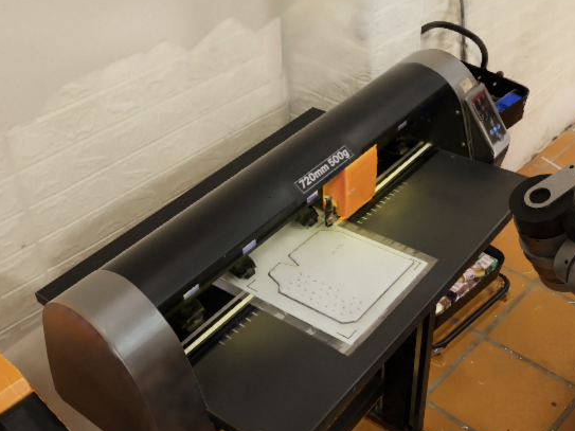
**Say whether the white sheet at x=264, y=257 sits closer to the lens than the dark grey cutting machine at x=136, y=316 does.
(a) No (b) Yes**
(a) No

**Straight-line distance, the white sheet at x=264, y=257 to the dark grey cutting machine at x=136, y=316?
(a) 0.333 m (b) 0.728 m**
(a) 0.333 m

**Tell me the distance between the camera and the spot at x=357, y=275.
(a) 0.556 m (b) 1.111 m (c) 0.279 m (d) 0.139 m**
(b) 1.111 m

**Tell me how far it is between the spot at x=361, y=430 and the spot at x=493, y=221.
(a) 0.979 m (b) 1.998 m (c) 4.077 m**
(a) 0.979 m

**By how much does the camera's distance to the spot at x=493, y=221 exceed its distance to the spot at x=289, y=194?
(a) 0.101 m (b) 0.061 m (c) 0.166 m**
(c) 0.166 m

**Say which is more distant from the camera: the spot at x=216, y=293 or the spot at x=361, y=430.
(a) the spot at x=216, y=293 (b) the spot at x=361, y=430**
(b) the spot at x=361, y=430

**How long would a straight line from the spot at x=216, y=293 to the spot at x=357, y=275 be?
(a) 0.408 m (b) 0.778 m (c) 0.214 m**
(c) 0.214 m

